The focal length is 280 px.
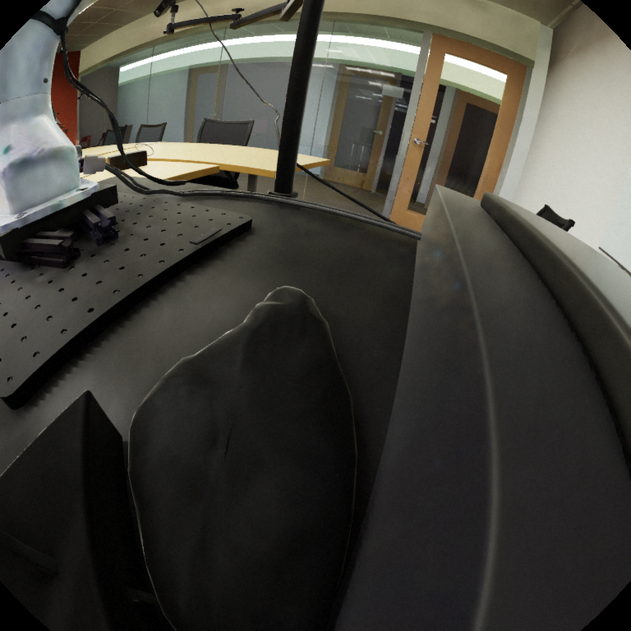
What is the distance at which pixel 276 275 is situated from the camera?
0.243 metres

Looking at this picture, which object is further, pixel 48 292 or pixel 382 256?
pixel 382 256

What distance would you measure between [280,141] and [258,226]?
16.3 centimetres

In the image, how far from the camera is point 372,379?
16.7 centimetres

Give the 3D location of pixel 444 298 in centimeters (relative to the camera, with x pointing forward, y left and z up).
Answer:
(12.2, -5.9, 0.8)

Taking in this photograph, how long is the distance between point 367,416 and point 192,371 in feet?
0.305

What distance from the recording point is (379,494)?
0.315 feet

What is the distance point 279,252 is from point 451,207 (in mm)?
168

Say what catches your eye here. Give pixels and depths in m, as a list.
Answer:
- black pouch [218, 548]: 0.064 m

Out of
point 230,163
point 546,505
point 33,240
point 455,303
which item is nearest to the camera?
point 546,505

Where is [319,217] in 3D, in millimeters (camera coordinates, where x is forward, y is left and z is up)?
(387, -5, 139)

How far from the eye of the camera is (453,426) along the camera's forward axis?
0.205 ft

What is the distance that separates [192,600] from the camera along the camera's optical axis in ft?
0.157

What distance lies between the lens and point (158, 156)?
1198 millimetres

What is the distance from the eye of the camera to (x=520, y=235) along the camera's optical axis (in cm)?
14.7

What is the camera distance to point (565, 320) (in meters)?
0.088

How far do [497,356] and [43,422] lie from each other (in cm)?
20.3

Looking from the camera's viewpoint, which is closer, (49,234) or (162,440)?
(162,440)
